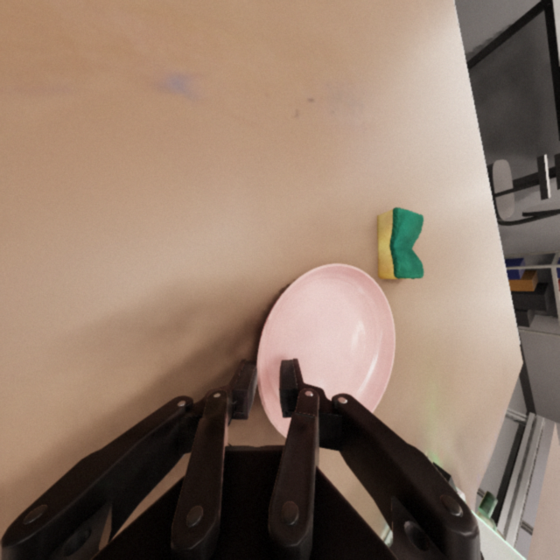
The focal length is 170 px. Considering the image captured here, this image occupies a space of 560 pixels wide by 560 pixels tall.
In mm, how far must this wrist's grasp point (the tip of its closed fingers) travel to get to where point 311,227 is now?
165

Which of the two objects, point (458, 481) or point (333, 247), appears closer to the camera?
point (333, 247)

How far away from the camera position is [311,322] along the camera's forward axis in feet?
0.647

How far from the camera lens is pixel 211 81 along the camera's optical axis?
15.9 cm

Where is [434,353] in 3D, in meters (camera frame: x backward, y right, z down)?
(-0.326, 0.304, 0.144)

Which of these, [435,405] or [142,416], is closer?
[142,416]

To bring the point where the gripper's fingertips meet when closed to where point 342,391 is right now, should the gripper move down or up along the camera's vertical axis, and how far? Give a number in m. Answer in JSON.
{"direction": "down", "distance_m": 0.062}

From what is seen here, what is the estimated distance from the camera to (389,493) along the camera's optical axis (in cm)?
6.3

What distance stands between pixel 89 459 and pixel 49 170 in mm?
176

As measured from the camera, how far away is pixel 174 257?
0.473 feet

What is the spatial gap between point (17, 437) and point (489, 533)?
0.567 meters

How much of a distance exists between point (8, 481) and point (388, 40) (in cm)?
66.2

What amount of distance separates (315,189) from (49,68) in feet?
0.747

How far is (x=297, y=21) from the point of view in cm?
20.2

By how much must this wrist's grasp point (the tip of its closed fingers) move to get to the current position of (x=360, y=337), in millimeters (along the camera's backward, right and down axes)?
(-77, 123, -4)

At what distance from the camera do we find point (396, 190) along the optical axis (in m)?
0.282

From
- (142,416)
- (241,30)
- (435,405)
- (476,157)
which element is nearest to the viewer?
(142,416)

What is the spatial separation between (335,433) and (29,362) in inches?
7.79

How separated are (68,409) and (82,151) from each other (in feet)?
0.605

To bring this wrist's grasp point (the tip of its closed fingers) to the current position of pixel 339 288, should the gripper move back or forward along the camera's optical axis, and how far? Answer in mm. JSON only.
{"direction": "forward", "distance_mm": 62}

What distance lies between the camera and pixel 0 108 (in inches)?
4.15

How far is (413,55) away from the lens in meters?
0.310

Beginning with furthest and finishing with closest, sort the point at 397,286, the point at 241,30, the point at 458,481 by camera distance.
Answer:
the point at 458,481
the point at 397,286
the point at 241,30

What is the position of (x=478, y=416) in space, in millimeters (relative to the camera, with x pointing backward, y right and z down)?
(-410, 490, 339)

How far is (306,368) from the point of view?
193 mm

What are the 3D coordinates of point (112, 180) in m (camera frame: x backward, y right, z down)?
(-0.128, -0.129, -0.077)
